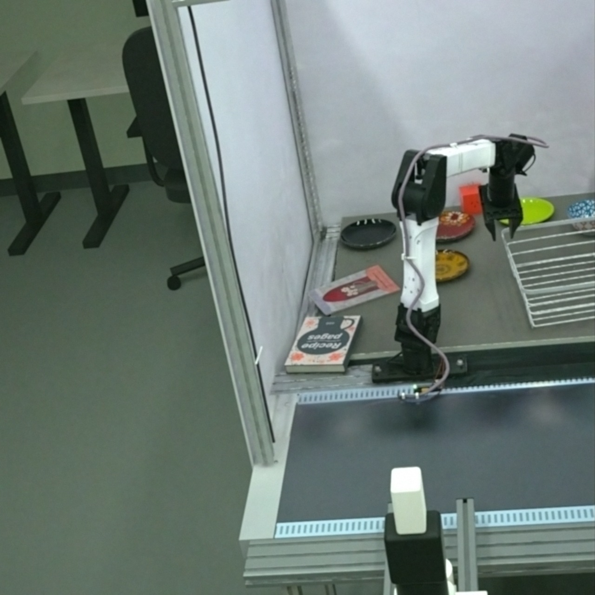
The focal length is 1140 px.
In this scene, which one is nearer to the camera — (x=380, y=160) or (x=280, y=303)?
(x=280, y=303)

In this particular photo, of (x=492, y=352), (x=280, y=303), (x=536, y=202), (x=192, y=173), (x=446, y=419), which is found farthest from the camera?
(x=536, y=202)

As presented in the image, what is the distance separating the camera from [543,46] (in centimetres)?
284.6

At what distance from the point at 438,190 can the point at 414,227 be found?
8.7cm

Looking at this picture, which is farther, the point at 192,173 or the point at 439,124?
the point at 439,124

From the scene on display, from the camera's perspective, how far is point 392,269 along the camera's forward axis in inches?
111.46

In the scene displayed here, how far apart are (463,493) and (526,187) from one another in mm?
1203

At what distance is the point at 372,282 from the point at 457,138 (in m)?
0.50

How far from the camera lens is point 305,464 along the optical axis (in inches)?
87.73

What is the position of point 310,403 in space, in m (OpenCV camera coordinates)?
(0.027, 0.223, 2.396)

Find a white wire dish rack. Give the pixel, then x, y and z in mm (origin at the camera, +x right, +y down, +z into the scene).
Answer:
(571, 287), at (578, -20, 2407)

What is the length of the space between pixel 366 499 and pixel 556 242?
1.01 meters

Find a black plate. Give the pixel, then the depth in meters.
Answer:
(373, 229), 3.025 meters

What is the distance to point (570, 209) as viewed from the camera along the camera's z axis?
9.327ft

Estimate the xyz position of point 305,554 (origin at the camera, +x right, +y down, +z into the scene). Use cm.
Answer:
(1.4, 45.5, 202.4)

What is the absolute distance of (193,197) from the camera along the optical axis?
1.97 m

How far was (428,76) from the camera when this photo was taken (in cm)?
291.6

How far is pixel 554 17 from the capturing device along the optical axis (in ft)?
9.21

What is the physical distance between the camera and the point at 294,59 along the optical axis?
2.90 m
